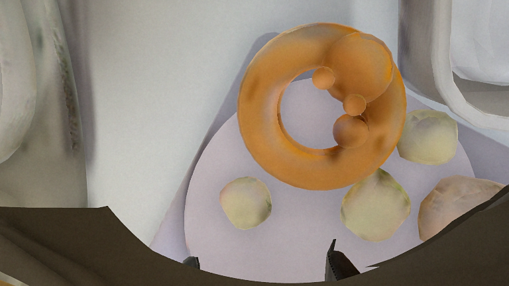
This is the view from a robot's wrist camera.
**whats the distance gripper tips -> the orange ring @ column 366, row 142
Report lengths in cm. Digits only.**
6.3

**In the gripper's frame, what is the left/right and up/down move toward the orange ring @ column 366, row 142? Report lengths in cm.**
3.8 to the right, 1.2 up

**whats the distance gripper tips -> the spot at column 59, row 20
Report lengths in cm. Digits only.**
14.2

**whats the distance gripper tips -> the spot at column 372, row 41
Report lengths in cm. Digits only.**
8.2

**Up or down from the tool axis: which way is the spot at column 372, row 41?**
up

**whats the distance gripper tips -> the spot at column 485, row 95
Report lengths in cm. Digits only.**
12.6

